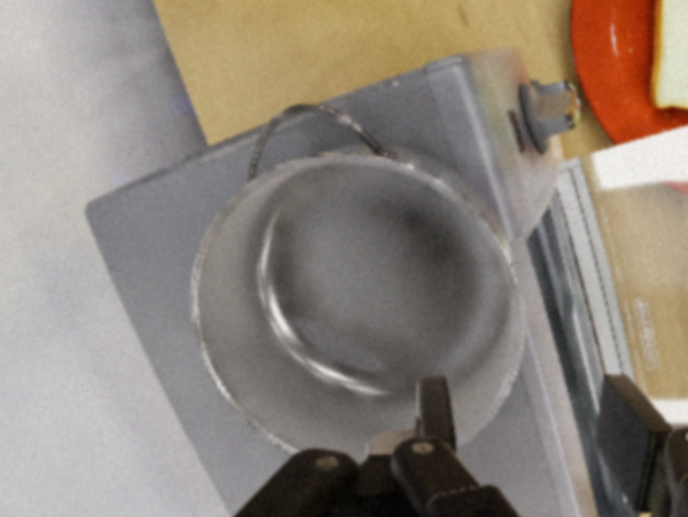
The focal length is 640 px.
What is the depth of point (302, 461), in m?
0.116
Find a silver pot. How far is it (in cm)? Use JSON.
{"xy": [377, 262], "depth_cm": 26.6}
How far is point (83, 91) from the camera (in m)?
0.460
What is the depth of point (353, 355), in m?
0.284
